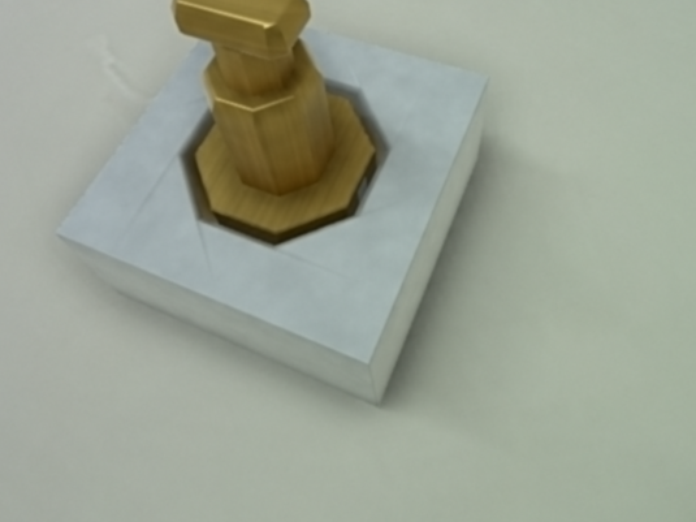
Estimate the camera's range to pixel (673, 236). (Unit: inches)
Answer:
4.4
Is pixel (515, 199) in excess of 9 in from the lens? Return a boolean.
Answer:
false
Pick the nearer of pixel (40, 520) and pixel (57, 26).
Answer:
pixel (40, 520)
